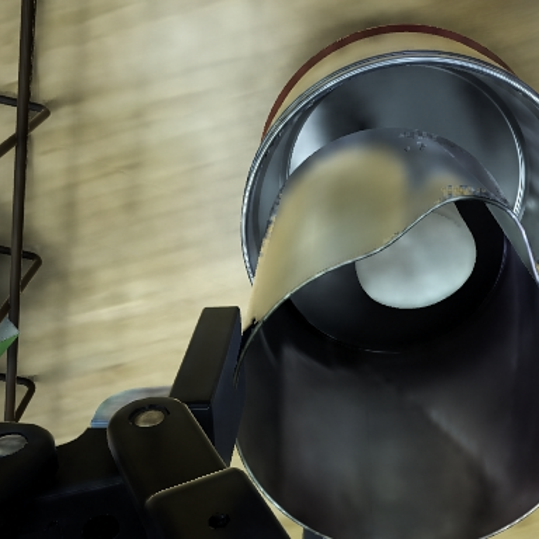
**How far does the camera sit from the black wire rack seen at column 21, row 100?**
25.9 cm

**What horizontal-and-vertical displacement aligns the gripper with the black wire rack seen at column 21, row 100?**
Left by 12.5 cm and up by 2.6 cm

